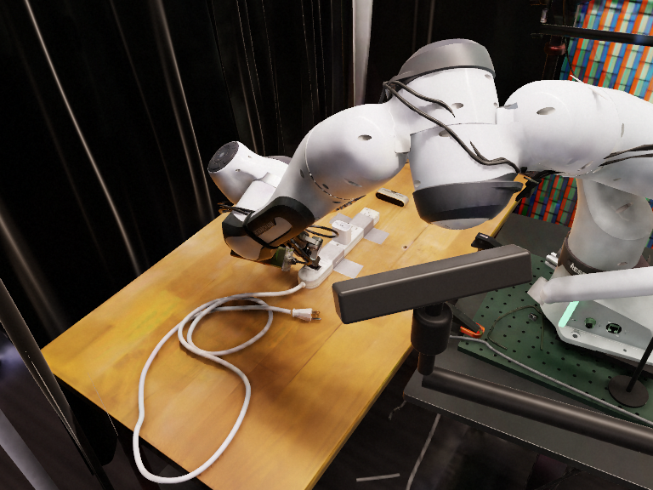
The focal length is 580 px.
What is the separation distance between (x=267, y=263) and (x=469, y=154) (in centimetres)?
54.0

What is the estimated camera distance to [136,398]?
1046mm

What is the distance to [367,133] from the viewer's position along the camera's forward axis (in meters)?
0.65

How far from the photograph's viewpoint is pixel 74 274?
124.2 cm

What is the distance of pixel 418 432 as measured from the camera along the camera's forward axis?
71.28 inches

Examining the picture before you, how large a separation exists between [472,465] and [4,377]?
5.220 feet

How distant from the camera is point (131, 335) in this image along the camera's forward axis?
1160mm

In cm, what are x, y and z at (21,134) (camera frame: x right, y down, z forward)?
(-52.8, -19.1, 101.4)

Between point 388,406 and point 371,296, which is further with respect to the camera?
point 388,406

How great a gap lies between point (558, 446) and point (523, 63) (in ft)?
3.44

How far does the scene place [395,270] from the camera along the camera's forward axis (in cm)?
50.6

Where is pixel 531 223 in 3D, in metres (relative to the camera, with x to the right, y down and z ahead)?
(0.458, -0.048, 1.281)

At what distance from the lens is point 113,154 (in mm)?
1204

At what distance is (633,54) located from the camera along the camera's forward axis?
1.46m

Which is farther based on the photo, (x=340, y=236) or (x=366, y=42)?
(x=366, y=42)

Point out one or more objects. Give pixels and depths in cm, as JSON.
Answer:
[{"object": "stand", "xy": [628, 394], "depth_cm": 91.5}, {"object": "white power strip", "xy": [324, 268], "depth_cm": 125.4}]

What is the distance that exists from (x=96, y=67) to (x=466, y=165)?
2.597ft

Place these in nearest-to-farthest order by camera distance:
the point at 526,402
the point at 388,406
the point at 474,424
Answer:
the point at 526,402 → the point at 474,424 → the point at 388,406
